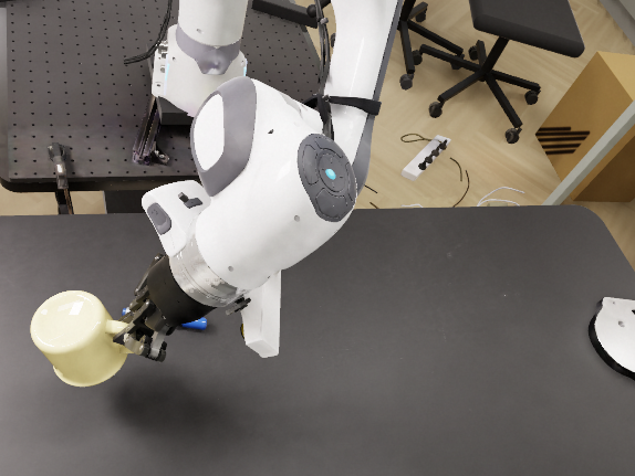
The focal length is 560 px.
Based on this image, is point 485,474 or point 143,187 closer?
point 485,474

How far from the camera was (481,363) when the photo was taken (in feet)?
3.122

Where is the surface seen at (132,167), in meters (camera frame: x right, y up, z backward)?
(-0.334, 0.123, -1.013)

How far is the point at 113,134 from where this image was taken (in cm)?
105.2

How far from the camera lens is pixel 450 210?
3.862 feet

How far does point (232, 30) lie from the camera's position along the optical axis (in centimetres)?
97.0

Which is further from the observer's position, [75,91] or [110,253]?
[75,91]

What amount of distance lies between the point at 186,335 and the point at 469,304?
0.518 m

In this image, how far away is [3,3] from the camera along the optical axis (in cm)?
121.8

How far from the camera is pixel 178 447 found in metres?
0.725

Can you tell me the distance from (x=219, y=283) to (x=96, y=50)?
2.921 ft

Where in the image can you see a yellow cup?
[80,359]

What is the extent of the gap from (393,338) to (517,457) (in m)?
0.269

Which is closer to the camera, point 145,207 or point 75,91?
point 145,207

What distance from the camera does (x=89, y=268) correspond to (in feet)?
2.836

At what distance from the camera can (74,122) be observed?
3.428 feet

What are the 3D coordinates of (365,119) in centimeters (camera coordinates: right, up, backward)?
(4.6, 11.4, -57.4)

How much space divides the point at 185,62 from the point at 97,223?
0.321 metres
